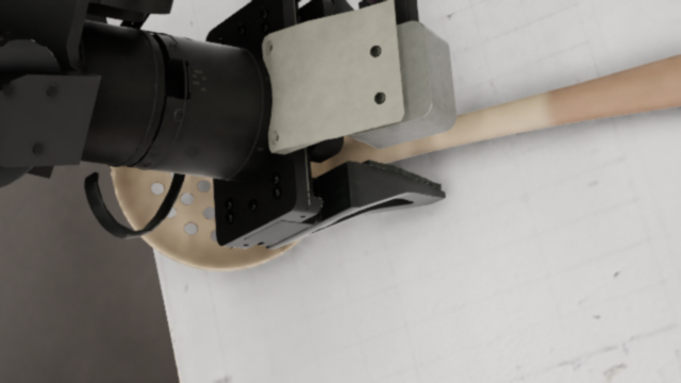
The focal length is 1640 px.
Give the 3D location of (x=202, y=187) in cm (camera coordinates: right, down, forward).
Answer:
(-6.9, -0.2, 82.0)

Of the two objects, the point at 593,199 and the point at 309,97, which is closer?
the point at 309,97

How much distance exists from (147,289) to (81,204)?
5.17 inches

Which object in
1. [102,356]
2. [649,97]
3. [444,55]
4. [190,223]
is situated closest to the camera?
[444,55]

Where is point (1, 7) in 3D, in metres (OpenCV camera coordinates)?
(-0.130, -0.070, 0.627)

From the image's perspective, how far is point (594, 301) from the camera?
28.27 inches

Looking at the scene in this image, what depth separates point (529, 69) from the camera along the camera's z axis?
757mm

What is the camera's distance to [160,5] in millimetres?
643

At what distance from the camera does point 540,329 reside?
72.6 cm

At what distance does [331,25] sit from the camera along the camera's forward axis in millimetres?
668

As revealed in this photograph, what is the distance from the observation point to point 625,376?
27.74 inches

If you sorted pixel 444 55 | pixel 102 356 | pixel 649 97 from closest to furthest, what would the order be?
pixel 444 55 < pixel 649 97 < pixel 102 356

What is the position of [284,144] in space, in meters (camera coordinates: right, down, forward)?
(-0.023, -0.019, 0.673)

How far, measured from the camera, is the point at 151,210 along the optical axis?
0.777 m

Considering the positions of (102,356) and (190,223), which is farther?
(102,356)

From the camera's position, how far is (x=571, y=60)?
74.8 cm

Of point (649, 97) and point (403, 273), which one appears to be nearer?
point (649, 97)

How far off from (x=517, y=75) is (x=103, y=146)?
0.209m

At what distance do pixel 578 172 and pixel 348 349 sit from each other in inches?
5.32

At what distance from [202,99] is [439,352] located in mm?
170

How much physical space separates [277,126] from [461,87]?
4.94 inches

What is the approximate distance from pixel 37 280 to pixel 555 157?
1.075 m

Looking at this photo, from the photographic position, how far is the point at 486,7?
0.773 meters
